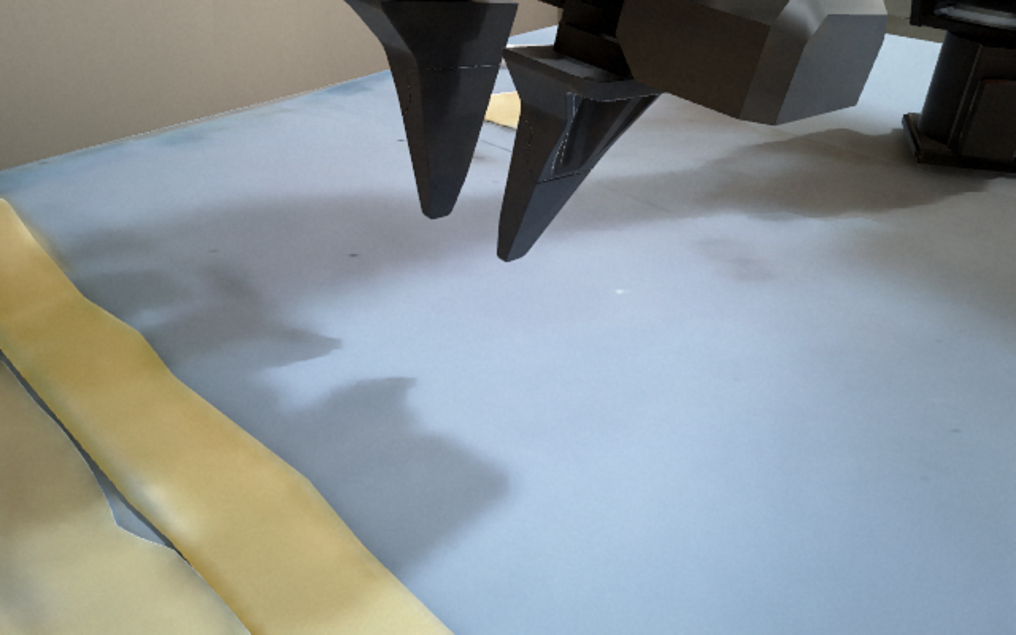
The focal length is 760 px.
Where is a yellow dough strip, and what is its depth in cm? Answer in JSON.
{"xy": [265, 575], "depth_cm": 19.4}
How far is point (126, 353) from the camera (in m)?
0.273
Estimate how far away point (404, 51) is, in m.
0.229
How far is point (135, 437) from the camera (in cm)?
23.7
